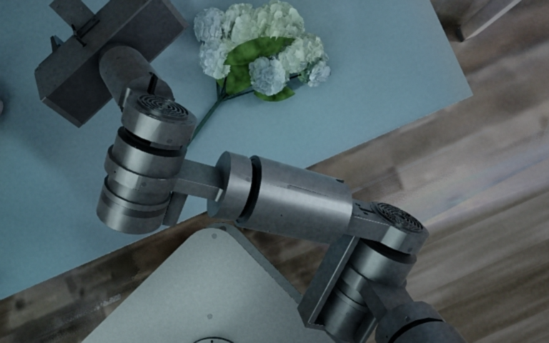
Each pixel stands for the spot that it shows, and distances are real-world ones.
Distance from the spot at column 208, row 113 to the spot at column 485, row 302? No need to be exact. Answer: 1.3 metres
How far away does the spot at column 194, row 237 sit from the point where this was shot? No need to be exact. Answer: 0.9 metres
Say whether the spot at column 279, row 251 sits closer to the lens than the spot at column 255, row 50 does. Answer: no
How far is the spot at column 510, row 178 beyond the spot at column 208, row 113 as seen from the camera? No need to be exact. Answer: 0.8 metres
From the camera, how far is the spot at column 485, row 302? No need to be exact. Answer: 1.4 metres
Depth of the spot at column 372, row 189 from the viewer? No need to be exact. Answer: 1.4 metres
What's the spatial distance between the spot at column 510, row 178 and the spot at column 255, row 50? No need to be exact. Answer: 1.2 metres
